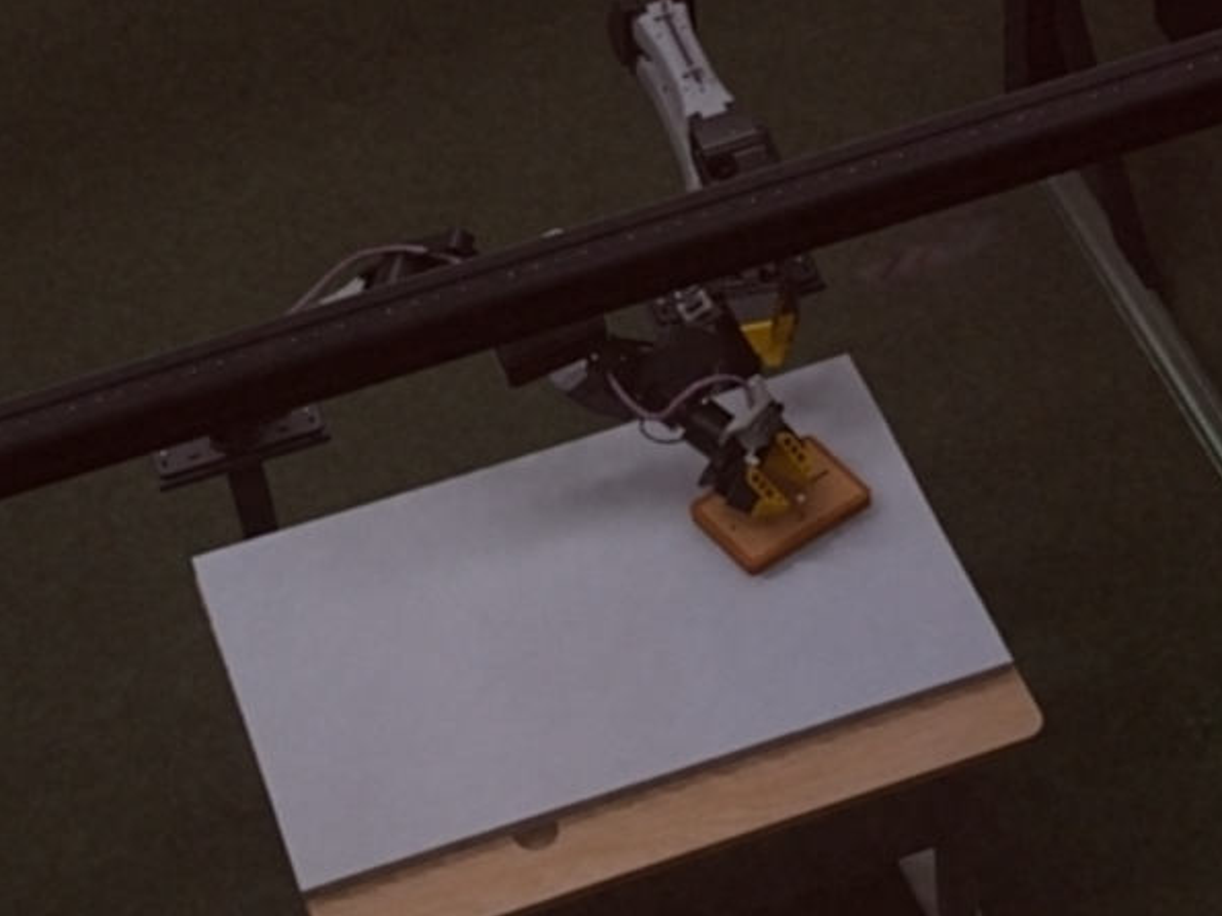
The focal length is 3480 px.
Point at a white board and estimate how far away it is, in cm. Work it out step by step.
Position in the image: (440, 637)
Edges: (248, 730), (929, 508)
Span in pixels = sqrt((929 - 248)^2 + (730 - 508)^2) = 716 px
Actual span: about 79.9 cm
Depth = focal length * actual span / span in pixels = 3480 * 79.9 / 716 = 388.3 cm
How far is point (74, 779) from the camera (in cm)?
455.8
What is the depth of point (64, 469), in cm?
209.0
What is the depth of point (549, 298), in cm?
210.9
